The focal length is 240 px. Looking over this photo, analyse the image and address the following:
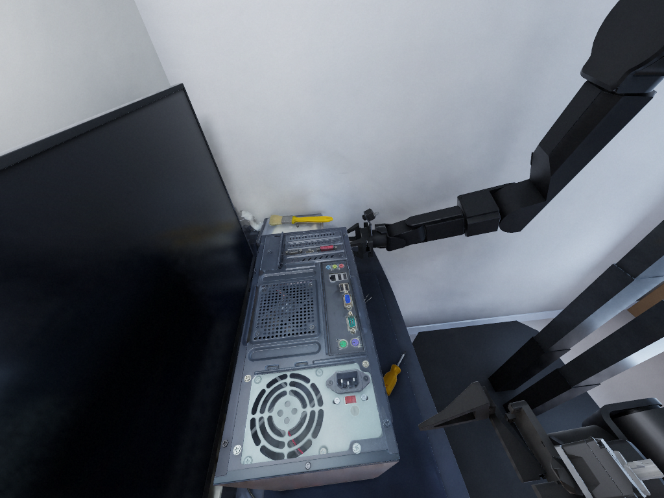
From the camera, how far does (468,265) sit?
1.02m

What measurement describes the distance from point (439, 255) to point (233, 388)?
0.89m

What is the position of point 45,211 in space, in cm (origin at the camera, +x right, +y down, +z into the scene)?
(-22.5, -3.0, 18.5)

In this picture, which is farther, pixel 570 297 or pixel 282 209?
pixel 570 297

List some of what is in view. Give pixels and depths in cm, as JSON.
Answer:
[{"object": "yellow paintbrush", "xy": [273, 220], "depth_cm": 71.6}, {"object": "computer case", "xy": [336, 406], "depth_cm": 25.1}]

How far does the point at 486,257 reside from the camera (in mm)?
995

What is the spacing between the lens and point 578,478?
13.6 cm

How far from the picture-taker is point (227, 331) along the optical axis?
0.47 meters

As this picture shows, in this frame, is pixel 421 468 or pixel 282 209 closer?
pixel 421 468

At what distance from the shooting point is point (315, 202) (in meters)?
0.74

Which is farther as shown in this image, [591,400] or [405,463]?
[591,400]

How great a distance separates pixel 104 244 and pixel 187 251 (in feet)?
0.45

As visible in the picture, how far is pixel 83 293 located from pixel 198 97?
1.668 feet

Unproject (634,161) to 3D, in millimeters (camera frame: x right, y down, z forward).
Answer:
(961, -279, 750)

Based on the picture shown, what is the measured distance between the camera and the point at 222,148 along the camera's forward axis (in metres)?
0.61

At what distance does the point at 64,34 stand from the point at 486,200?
2.740ft

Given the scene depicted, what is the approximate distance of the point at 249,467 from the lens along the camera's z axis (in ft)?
0.72

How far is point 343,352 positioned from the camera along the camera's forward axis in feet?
0.96
